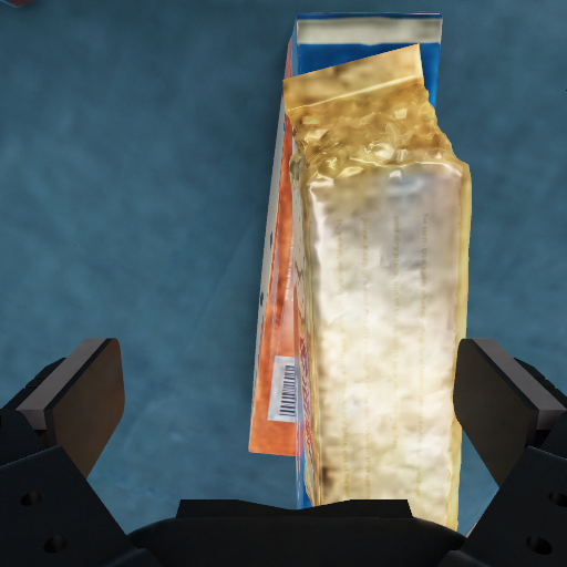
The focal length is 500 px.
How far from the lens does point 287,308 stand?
265mm

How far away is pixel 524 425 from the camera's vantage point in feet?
0.300

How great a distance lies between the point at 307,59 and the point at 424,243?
3.17 inches

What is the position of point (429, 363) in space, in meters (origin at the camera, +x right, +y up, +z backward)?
(0.050, -0.028, -0.173)

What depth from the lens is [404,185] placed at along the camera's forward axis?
155 mm

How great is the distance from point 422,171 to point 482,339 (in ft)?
0.191

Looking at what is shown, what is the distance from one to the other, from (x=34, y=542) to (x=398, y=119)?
149mm

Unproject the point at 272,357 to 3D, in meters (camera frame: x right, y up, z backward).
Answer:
(-0.006, -0.040, -0.273)

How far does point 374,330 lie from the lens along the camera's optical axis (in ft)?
0.554

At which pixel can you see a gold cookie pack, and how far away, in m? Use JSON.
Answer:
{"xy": [358, 202], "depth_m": 0.156}

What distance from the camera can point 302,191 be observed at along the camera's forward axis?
0.158 metres

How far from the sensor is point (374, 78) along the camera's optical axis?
0.165 meters

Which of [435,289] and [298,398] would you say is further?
[298,398]

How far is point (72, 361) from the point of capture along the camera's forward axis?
109 mm

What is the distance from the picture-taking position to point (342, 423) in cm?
17.9

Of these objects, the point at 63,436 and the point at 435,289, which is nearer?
the point at 63,436

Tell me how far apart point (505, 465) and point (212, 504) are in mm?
63

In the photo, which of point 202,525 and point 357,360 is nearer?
point 202,525
